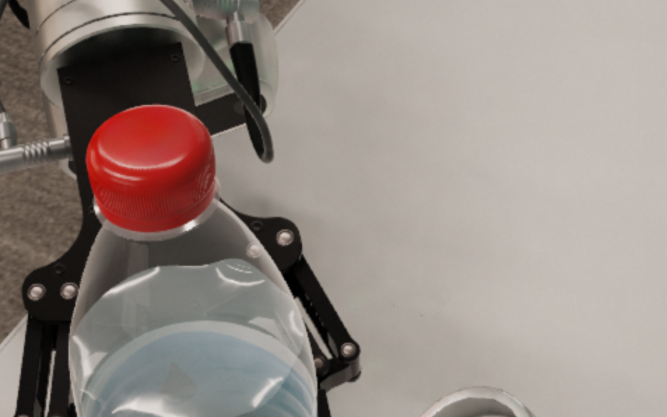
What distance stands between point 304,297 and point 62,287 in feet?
0.26

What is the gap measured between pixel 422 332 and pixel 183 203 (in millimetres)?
266

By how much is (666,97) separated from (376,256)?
14.8 cm

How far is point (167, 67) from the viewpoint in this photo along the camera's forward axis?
628 mm

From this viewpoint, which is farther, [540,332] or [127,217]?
[540,332]

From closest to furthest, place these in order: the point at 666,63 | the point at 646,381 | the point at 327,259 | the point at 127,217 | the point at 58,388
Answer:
1. the point at 127,217
2. the point at 58,388
3. the point at 646,381
4. the point at 327,259
5. the point at 666,63

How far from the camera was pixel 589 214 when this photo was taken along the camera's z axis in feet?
2.46

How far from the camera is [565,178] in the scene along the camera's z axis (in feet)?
2.52

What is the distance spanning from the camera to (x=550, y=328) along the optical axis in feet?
2.33

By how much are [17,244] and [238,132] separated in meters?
1.09

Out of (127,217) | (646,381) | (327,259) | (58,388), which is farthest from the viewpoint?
(327,259)

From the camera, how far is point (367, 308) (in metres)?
0.73

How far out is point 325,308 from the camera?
589 millimetres

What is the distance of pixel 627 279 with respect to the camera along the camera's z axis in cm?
72.4

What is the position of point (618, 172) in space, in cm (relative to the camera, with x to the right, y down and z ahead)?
(11.6, -1.5, 76.6)

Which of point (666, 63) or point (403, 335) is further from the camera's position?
point (666, 63)

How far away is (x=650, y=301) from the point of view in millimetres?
714

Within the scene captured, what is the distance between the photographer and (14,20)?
2120 millimetres

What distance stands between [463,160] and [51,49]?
0.713 feet

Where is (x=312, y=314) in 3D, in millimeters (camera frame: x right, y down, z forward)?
(-7, 34, 605)

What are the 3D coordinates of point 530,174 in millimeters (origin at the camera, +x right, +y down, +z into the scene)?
(81, -14, 771)

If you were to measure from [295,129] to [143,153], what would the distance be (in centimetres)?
34.6
